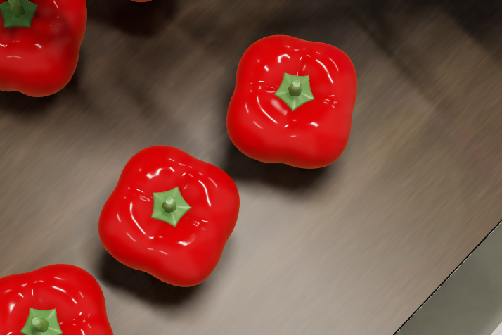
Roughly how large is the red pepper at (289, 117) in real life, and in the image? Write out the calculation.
Actual size ≈ 7.3 cm
Edge pixels: (280, 162), (305, 40)
Apparent size = sqrt((305 - 280)^2 + (162 - 40)^2) = 125 px
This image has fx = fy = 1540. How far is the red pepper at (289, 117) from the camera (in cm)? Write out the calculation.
Depth = focal length * actual size / apparent size = 1540 * 7.3 / 125 = 89.9 cm
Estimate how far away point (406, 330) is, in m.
1.713
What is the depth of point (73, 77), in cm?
98.6
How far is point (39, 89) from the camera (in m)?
0.917
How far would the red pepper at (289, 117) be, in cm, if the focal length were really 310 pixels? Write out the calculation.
Depth = focal length * actual size / apparent size = 310 * 7.3 / 125 = 18.1 cm
